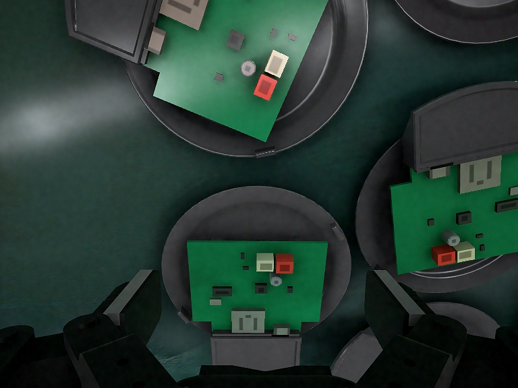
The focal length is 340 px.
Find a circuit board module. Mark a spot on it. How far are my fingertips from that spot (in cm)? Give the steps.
Where the fingertips would meet: pixel (262, 285), depth ~ 14.9 cm
Circuit board module: pixel (241, 258), depth ~ 14.9 cm
Ahead = object depth - fingertip depth = 14.9 - 14.9 = 0.0 cm
Right of the fingertips ~ -0.9 cm
Down from the fingertips ~ -1.2 cm
Straight-line distance = sqrt(ahead**2 + right**2 + down**2) = sqrt(0.0**2 + (-0.9)**2 + (-1.2)**2) = 1.5 cm
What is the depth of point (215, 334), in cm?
16.4
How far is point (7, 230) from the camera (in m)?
0.160
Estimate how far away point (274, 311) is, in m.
0.162
